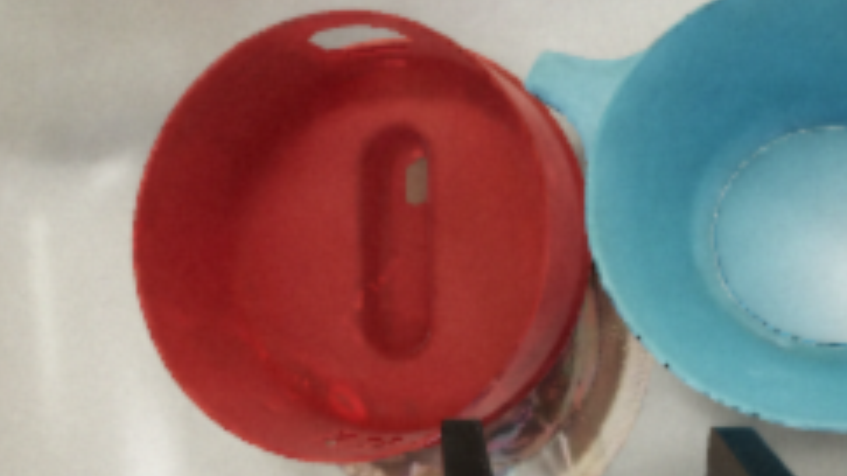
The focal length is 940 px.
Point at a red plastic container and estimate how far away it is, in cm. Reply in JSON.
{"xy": [267, 176], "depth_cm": 31.3}
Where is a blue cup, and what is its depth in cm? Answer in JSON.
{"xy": [743, 246], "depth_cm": 25.5}
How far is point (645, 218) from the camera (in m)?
0.24
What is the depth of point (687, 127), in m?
0.24
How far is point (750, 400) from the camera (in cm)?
19.5
